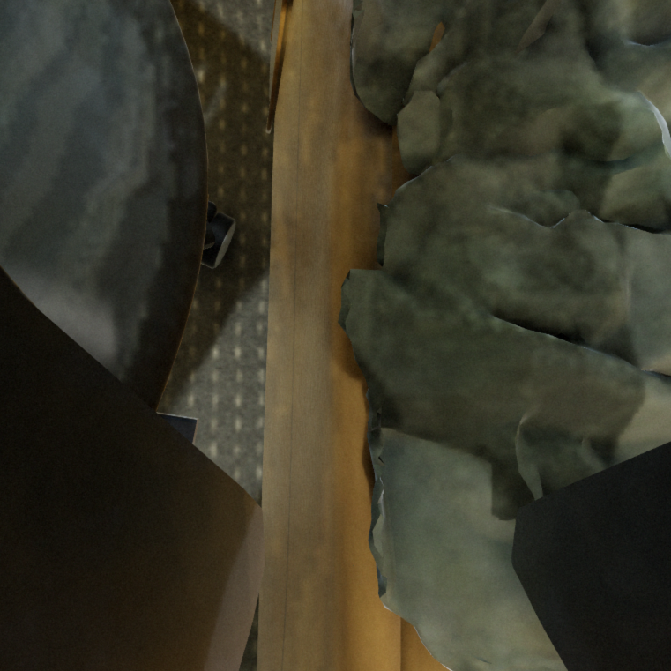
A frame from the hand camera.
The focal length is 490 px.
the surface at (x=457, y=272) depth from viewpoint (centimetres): 10.2
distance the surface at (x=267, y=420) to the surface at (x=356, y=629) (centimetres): 29.2
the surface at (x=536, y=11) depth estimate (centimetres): 11.2
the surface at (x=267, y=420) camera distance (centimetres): 41.2
